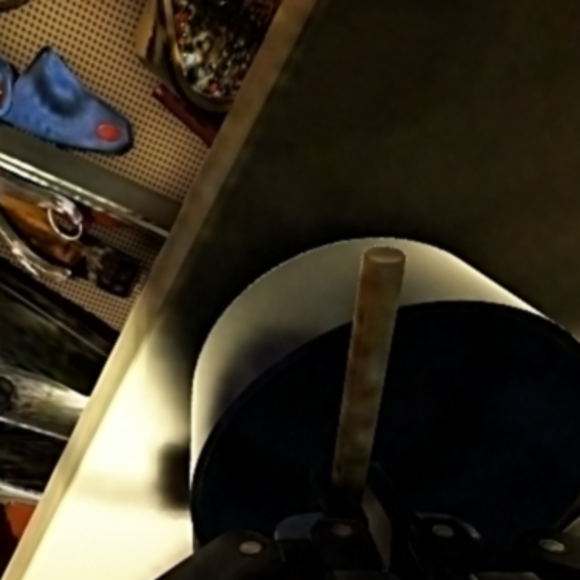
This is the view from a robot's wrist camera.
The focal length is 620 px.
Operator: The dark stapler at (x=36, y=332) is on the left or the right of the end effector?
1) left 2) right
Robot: 1) left
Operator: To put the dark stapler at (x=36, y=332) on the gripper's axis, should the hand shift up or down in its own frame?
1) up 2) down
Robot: 1) up
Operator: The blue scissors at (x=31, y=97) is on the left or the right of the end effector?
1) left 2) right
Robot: 1) left
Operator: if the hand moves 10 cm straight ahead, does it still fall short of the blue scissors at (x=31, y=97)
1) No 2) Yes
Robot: 2) Yes
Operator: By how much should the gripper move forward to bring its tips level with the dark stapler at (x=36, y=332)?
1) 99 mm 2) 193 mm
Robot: 2) 193 mm
